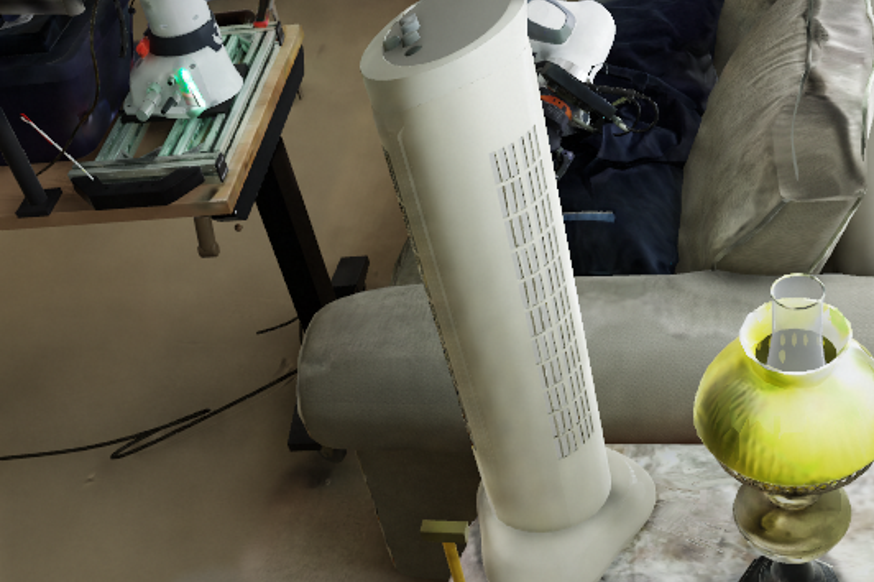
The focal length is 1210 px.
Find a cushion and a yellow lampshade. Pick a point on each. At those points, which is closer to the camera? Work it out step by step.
Cushion: at (782, 94), depth ≈ 182.7 cm
Yellow lampshade: at (730, 403), depth ≈ 123.5 cm
Compare the depths: 123.5 < 182.7
Closer: yellow lampshade
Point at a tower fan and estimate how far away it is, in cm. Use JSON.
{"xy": [521, 281], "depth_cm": 129.5}
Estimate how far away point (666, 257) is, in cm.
198.1
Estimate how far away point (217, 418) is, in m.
2.76
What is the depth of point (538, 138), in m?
1.21
